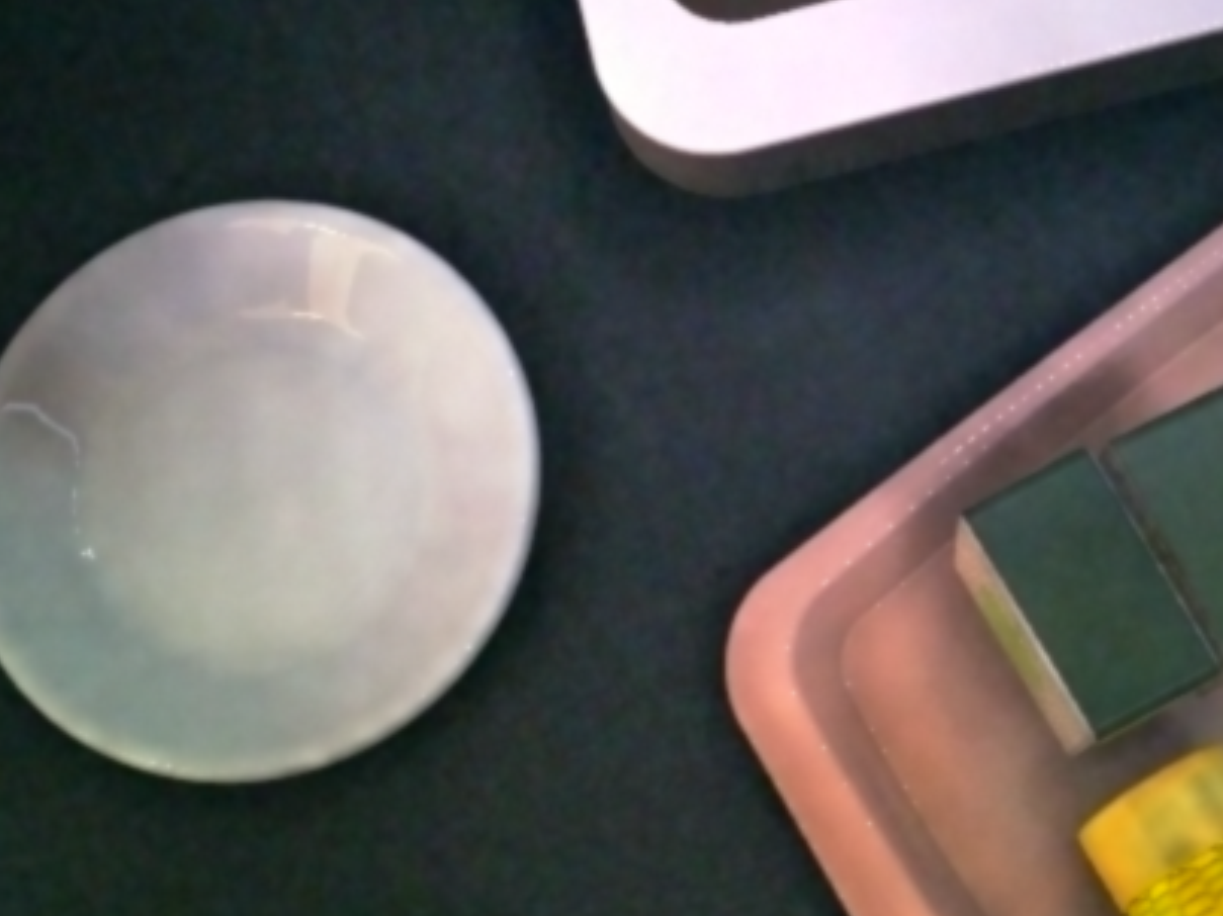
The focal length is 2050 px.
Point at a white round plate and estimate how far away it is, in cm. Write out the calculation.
Pixel: (256, 468)
Endpoints: (248, 200), (248, 782)
Span in pixels = 782 − 200 = 582 px
Actual span ≈ 9.9 cm
Depth = focal length × actual span / span in pixels = 2050 × 9.9 / 582 = 34.9 cm
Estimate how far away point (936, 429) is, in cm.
34.0
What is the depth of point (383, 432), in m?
0.35
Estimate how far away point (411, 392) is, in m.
0.35
